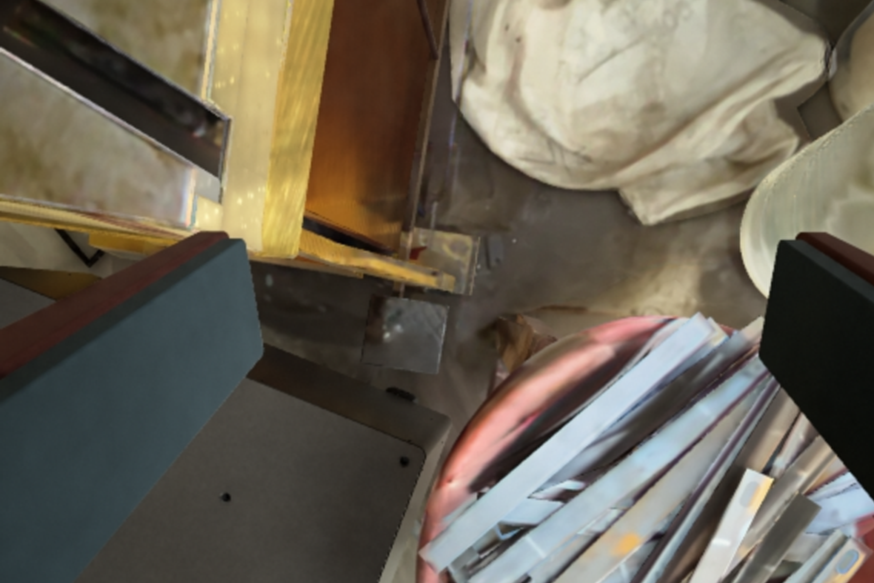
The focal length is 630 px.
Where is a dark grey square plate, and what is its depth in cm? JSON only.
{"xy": [420, 333], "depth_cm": 89.6}
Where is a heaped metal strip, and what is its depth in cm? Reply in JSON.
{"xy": [571, 517], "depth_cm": 45.9}
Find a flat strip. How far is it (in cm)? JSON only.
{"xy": [800, 477], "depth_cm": 44.1}
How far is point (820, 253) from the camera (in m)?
0.08
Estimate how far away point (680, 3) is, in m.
0.95
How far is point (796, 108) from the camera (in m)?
0.98
